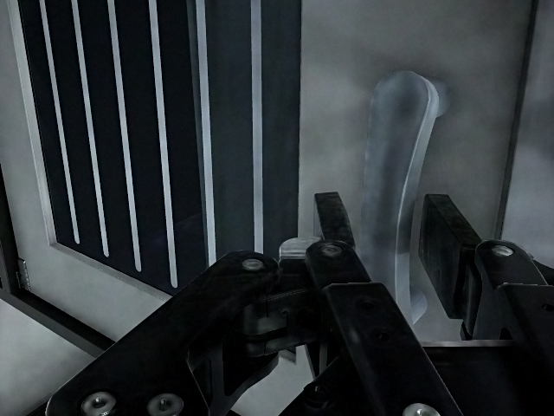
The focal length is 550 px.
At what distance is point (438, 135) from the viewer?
0.18 metres

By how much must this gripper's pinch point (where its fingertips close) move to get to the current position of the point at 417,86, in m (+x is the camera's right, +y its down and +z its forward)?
(0.009, -0.039, -0.016)

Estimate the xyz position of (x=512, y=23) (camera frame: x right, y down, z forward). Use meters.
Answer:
(0.068, -0.053, 0.158)

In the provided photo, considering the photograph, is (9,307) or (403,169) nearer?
(403,169)

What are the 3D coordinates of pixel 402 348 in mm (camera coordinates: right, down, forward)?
(20, 22, 87)

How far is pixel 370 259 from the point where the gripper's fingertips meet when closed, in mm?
13

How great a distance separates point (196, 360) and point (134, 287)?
0.782 feet

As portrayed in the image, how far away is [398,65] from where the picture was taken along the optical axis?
0.601 ft

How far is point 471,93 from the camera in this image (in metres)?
0.17

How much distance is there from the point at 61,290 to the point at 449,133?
305 mm

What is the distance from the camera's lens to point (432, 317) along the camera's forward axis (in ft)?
0.67

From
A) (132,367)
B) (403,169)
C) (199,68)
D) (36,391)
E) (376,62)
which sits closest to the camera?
(132,367)

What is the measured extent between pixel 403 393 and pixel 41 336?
53.6cm

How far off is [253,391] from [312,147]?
0.14 meters

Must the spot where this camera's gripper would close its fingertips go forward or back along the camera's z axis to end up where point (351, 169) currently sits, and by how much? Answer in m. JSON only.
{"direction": "forward", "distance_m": 0.034}

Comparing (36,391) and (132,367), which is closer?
(132,367)

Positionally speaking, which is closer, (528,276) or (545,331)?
(545,331)

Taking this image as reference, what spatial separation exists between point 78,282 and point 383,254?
259mm

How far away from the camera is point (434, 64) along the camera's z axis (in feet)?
0.58

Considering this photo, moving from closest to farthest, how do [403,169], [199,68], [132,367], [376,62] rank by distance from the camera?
[132,367], [403,169], [376,62], [199,68]

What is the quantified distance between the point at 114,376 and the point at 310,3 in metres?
0.15

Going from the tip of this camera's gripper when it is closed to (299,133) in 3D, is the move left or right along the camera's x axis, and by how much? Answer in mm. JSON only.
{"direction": "left", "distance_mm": 22}

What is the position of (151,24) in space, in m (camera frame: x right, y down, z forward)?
(-0.059, -0.087, 0.260)

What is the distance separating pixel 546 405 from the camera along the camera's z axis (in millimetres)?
81

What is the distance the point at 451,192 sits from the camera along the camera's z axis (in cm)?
18.5

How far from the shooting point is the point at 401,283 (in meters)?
0.18

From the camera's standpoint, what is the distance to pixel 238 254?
124 millimetres
